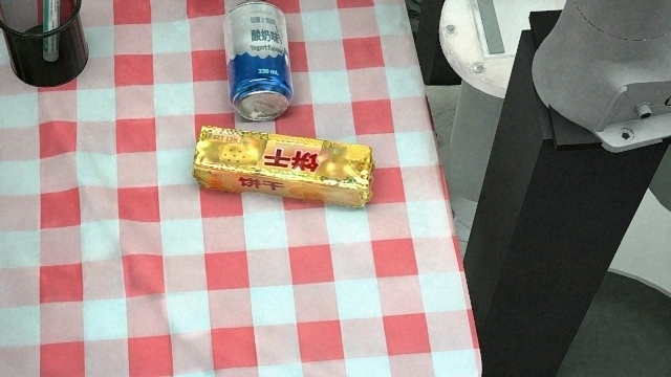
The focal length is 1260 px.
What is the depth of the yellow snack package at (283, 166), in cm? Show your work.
Real size: about 17.6 cm
Opposite edges: (193, 155), (373, 177)
Size in pixels = sqrt((373 - 193)^2 + (177 - 155)^2) = 181 px
Distance from the camera = focal length * real size / size in pixels = 1260 * 17.6 / 181 = 122.5 cm
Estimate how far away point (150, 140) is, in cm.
128.4
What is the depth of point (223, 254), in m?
1.218
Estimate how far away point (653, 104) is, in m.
1.272
